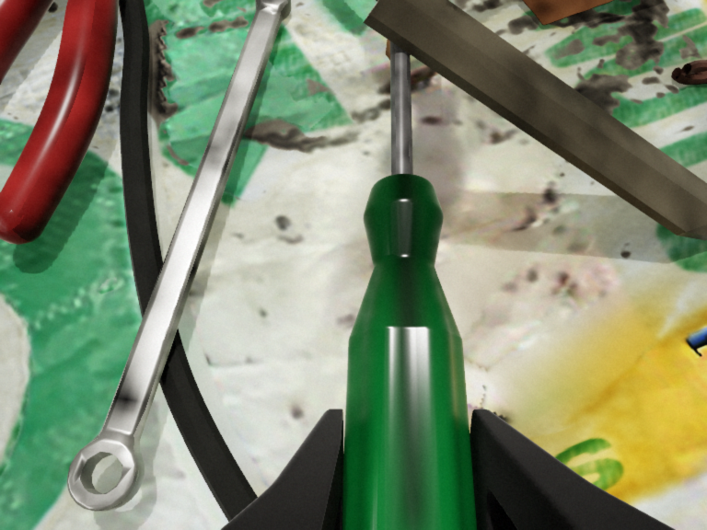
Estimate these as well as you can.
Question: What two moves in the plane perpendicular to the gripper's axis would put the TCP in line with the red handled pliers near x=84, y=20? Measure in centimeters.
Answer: Shift 10.3 cm left and 7.4 cm up.

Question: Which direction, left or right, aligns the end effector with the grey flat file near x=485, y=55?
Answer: Right for the grey flat file near x=485, y=55.

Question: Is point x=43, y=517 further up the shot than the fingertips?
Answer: No.

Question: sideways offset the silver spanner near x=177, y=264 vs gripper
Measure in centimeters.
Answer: About 6.4 cm left.

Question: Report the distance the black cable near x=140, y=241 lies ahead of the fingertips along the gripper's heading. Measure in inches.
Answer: Around 3.2 in to go.

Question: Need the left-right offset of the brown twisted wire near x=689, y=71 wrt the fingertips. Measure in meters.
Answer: Roughly 0.118 m right.

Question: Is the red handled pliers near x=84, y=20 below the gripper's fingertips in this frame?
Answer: No.

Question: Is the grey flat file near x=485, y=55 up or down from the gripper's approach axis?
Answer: It's up in the gripper's frame.

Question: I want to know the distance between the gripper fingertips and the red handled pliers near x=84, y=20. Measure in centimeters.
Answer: approx 17.8 cm

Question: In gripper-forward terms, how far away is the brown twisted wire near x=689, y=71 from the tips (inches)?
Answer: About 5.4 in, forward only.

